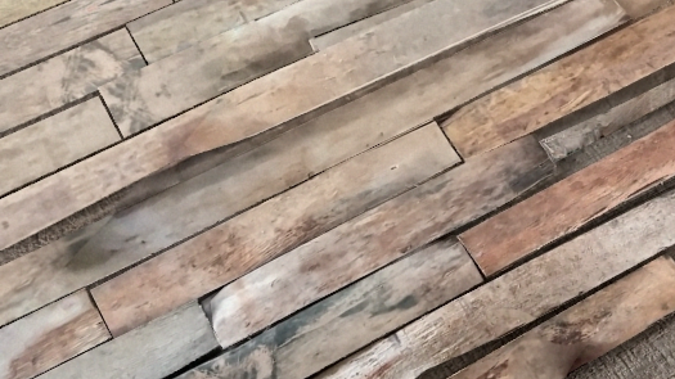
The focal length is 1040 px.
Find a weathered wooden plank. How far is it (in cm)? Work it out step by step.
Location: (301, 282)
Opposite edges: (212, 322), (545, 150)
Size in the image = √((545 - 212)² + (322 - 150)²) = 375 px
Physical size ≈ 51.6 cm
Distance from the camera = focal length · physical size / size in the image = 1040 · 51.6 / 375 = 143.1 cm
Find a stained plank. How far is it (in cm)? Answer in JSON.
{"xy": [248, 364], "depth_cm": 129.2}
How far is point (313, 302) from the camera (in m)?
1.34
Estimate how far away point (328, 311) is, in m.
1.33
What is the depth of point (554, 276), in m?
1.38
